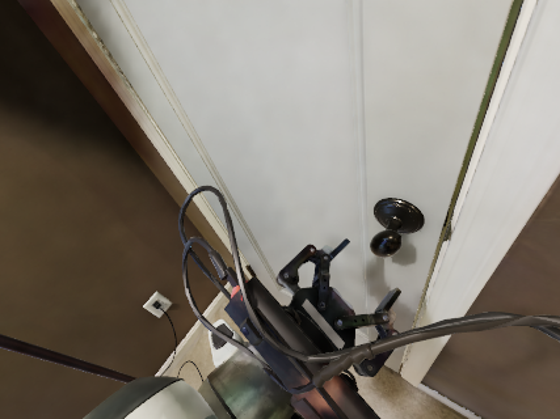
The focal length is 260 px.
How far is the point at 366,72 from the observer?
25.6 cm

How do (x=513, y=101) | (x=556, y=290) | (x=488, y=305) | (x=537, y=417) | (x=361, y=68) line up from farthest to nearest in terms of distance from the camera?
1. (x=537, y=417)
2. (x=488, y=305)
3. (x=556, y=290)
4. (x=361, y=68)
5. (x=513, y=101)

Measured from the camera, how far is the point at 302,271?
31.21 inches

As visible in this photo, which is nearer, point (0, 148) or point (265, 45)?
point (265, 45)

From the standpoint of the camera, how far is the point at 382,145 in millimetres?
306

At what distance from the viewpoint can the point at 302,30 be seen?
0.896 feet

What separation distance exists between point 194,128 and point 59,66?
0.394 meters

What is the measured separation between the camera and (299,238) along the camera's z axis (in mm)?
638

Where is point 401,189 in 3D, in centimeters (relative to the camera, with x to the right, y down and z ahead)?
(15.7, -2.6, 33.5)

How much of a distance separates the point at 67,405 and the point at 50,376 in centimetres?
15.1

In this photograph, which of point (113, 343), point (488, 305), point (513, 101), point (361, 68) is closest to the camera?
point (513, 101)

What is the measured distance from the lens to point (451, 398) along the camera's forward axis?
823mm

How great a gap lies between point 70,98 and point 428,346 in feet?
3.488

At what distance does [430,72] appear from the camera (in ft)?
0.739

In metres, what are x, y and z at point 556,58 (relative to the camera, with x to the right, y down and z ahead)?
(0.185, -0.101, 0.172)

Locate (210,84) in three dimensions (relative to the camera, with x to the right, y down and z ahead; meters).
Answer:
(-0.110, -0.198, 0.416)

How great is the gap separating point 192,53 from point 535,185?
1.459ft

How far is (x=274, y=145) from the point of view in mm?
436

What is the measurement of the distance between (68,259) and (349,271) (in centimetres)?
77.6

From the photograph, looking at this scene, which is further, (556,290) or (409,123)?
(556,290)

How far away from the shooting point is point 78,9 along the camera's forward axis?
45.2 centimetres

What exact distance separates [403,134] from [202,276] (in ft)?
3.637

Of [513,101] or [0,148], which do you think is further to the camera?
[0,148]
